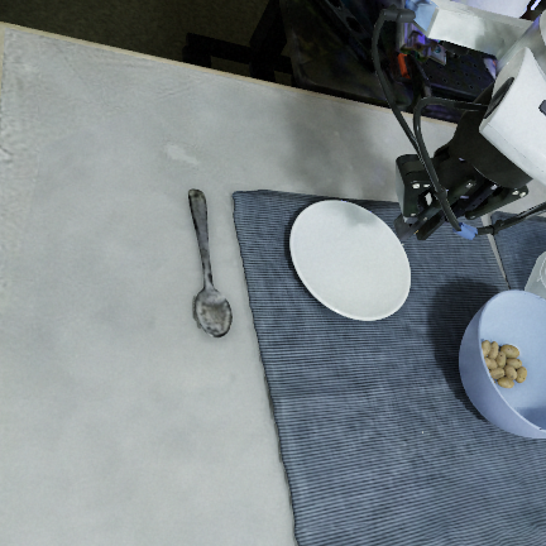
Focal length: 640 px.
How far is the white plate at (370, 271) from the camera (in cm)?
64.9
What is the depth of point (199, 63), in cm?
170.9
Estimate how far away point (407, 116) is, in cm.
83.6
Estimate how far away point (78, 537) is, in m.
0.439
